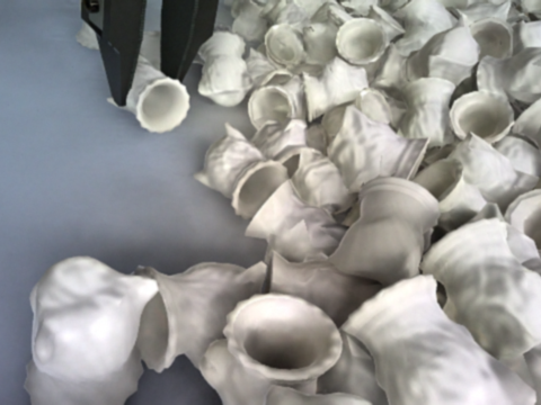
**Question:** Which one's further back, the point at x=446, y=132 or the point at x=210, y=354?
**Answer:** The point at x=446, y=132.

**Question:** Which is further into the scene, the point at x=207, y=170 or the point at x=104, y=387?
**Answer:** The point at x=207, y=170 is further away.

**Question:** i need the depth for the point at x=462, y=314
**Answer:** The camera is 103 millimetres from the point at x=462, y=314.

